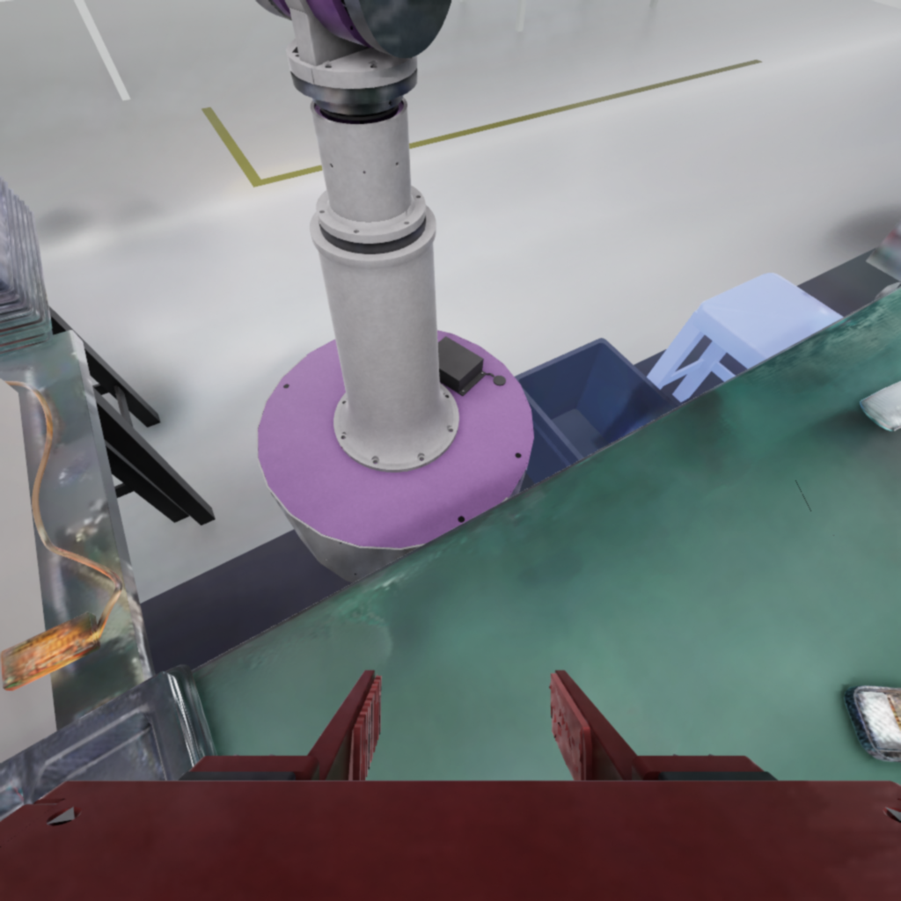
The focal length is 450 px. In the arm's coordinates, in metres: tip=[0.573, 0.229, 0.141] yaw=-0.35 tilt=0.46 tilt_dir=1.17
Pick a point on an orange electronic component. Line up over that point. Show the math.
Orange electronic component: at (44, 646)
Going straight down, the gripper lands at: (454, 718)
Error right in the picture ≈ -0.338 m
Error up in the picture ≈ 0.056 m
Picture right, in the arm's axes = (cos(yaw), sin(yaw)) = (cos(-0.35), sin(-0.35)) = (0.939, -0.343)
Picture up, in the arm's axes = (-sin(yaw), cos(yaw)) = (0.343, 0.939)
Move = error right × picture right + error up × picture up = -0.338 × (0.939, -0.343) + 0.056 × (0.343, 0.939) = (-0.298, 0.169) m
Target = tip + move = (0.573, 0.229) + (-0.298, 0.169) = (0.275, 0.398) m
Distance to move = √((-0.298)² + 0.169²) = 0.343 m
Lined up already (within 0.02 m)? 0.343 ≥ 0.02, so no
